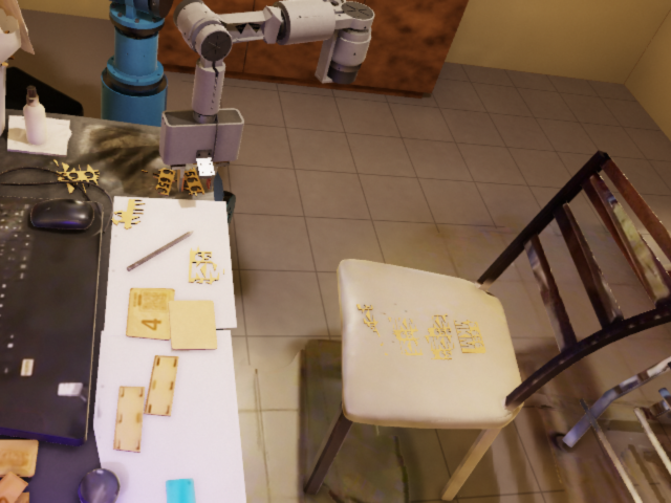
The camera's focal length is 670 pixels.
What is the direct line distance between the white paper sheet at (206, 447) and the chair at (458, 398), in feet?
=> 2.3
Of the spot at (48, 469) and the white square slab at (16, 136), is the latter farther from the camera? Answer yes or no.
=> Yes.
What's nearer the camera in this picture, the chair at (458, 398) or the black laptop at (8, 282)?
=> black laptop
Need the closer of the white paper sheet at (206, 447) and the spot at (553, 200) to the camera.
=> white paper sheet at (206, 447)
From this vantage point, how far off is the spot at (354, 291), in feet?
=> 5.3
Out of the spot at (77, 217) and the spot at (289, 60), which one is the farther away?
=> spot at (289, 60)
